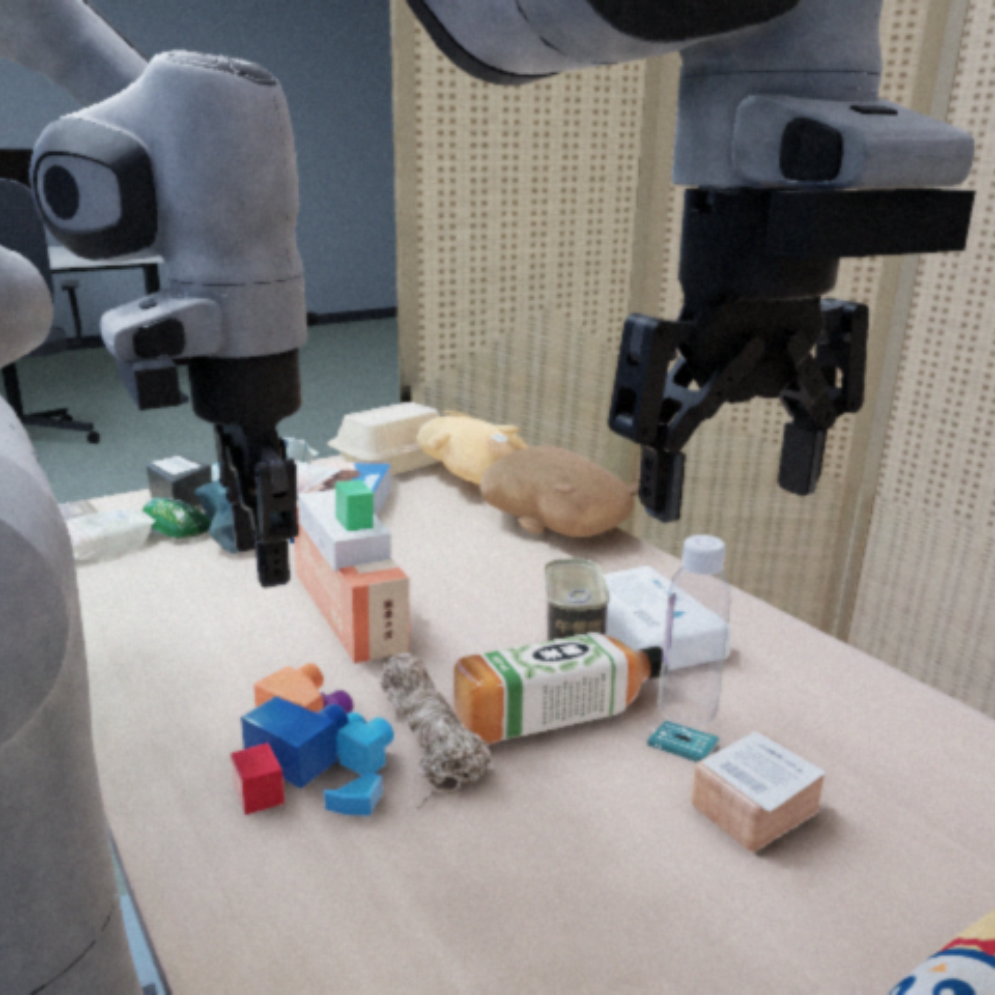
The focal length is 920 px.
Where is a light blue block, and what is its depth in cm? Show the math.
Position in the image: (359, 797)
Endpoints: (323, 794), (381, 794)
Apparent size = 381 - 323 = 58 px
Physical size ≈ 4.3 cm
Depth = focal length · physical size / apparent size = 920 · 4.3 / 58 = 68.2 cm
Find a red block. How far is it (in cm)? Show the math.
Position in the image: (264, 788)
Endpoints: (249, 748), (266, 808)
Apparent size = √((266 - 249)² + (808 - 748)²) = 62 px
Physical size ≈ 4.6 cm
Depth = focal length · physical size / apparent size = 920 · 4.6 / 62 = 68.3 cm
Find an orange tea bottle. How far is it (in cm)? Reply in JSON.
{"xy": [515, 685], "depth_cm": 75.7}
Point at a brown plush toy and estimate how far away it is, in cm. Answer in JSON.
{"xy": [600, 496], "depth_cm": 112.2}
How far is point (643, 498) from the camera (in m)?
0.470
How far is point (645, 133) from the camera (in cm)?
171.9
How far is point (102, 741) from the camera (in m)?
0.777
